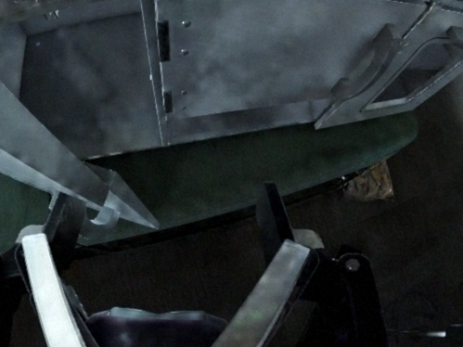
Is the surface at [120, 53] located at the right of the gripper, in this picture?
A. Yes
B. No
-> B
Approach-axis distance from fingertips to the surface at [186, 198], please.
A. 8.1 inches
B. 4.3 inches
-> A
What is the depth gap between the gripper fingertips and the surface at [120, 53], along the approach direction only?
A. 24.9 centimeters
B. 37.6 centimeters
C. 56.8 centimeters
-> B
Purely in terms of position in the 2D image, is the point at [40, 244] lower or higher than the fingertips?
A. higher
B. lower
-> B
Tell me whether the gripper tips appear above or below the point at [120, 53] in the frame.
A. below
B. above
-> A
